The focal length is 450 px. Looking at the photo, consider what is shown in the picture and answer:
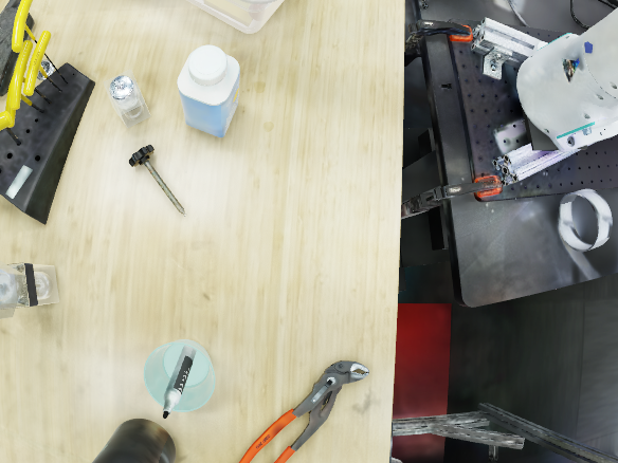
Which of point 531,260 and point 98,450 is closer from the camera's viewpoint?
point 98,450

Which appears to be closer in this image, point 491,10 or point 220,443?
point 220,443

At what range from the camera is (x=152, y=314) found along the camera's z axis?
20.71 inches

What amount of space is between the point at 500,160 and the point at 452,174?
0.254ft

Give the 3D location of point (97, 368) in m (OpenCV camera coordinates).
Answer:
(-0.265, 0.175, 0.507)

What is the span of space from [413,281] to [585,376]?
0.873 meters

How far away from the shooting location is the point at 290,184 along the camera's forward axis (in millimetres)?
570

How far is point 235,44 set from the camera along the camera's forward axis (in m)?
0.575

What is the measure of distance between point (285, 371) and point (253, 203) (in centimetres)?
21.4

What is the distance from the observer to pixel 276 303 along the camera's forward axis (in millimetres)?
553

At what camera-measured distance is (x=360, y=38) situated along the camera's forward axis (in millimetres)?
607

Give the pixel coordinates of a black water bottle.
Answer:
(142,441)

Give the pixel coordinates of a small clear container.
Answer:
(133, 103)

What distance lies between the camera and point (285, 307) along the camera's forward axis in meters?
0.554

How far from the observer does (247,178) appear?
22.10 inches

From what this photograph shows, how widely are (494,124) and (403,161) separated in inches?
27.67

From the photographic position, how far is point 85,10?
54.1cm

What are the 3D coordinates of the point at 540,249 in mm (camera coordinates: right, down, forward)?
(363, 37, 647)
